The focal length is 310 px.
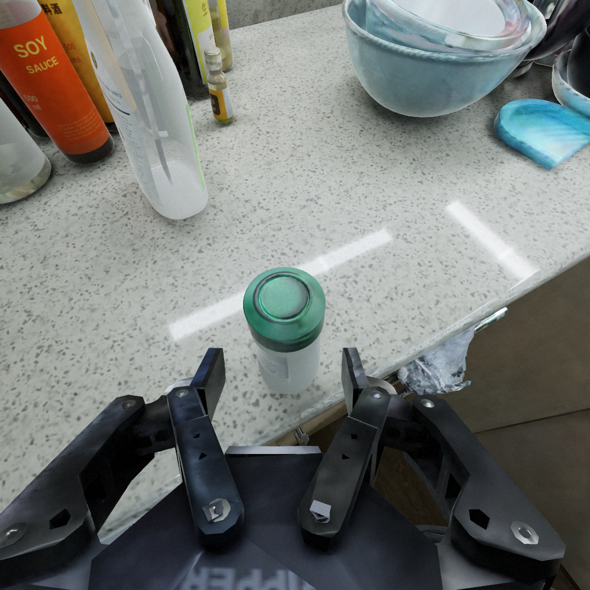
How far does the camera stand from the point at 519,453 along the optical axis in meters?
0.727

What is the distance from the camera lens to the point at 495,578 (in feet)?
0.242

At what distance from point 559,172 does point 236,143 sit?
0.382 m

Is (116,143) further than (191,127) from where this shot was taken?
Yes

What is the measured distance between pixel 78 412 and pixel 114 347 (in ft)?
0.172

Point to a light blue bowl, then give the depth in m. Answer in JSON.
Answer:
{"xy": [475, 77], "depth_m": 0.315}

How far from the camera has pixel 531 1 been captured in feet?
1.256

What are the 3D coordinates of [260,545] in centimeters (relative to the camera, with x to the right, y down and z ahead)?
(-0.8, 6.0, 7.5)

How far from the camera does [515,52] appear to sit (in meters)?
0.300

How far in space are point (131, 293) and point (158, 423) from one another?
0.193m

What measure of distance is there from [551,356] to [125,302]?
0.663 metres

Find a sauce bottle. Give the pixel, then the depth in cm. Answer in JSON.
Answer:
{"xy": [52, 92], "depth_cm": 29.8}

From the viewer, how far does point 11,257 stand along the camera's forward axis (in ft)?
0.985

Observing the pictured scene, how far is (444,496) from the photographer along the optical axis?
4.06 inches

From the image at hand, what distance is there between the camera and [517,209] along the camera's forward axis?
0.330m

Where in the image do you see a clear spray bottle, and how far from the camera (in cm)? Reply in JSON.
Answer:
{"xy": [134, 94], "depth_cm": 22.4}

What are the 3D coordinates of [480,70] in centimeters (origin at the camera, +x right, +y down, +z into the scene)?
(18.5, -22.3, 30.9)

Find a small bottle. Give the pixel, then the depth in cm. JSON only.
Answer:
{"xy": [225, 104], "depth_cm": 38.5}

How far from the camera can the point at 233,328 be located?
0.862 ft

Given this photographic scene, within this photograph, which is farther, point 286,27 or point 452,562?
point 286,27

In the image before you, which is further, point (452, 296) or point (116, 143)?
point (116, 143)
